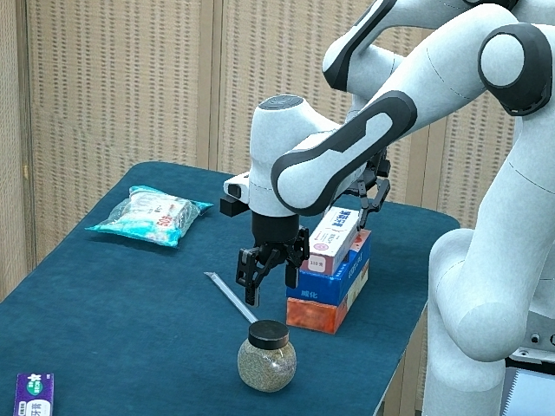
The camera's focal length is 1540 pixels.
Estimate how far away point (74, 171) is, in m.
3.87
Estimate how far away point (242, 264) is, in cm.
238.9
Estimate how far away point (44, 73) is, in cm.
377.1
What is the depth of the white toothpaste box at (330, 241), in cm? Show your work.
True size ≈ 7.1 cm
Opposite edges: (313, 231), (347, 251)
Apparent size = √((347 - 313)² + (251 - 231)²) = 39 px
Distance = focal length · true size / apparent size = 1540 · 7.1 / 39 = 280.4 cm
